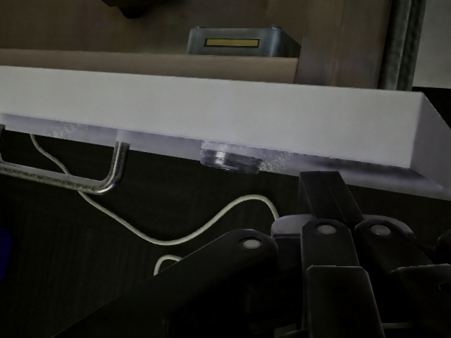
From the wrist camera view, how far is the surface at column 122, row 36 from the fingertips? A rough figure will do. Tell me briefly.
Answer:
The surface at column 122, row 36 is 8in away.
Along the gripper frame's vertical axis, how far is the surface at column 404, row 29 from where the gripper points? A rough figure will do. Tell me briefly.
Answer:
It's 2in up.
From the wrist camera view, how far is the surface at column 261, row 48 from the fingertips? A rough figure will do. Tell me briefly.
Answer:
The surface at column 261, row 48 is 2in away.
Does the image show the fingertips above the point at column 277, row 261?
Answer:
Yes.
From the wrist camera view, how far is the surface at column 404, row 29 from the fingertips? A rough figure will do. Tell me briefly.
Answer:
The surface at column 404, row 29 is 3in away.
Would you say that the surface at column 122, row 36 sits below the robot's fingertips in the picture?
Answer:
No.
